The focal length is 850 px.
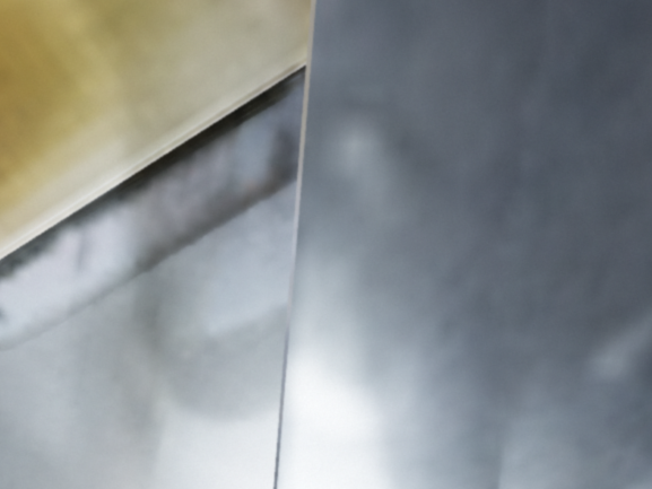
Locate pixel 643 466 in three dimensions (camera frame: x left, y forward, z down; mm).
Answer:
(-36, 94, 25)

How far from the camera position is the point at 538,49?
6.8cm

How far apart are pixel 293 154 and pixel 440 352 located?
85 mm

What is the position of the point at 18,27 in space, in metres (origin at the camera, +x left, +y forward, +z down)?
(0.044, 0.128, -0.031)

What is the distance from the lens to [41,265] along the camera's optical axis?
0.535 ft

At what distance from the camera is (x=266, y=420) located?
186 mm

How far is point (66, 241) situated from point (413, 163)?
107 mm

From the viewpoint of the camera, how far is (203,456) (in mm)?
189

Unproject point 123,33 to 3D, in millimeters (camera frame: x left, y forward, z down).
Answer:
(30, 130, -30)

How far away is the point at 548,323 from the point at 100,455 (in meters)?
0.132

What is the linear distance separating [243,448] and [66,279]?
56mm

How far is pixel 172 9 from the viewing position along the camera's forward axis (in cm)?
12.9

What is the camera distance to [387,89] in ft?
0.222

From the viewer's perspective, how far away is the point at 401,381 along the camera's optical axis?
82 millimetres

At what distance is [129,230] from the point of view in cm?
16.2

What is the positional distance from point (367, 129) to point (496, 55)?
0.44 inches

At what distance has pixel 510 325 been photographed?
0.265 feet
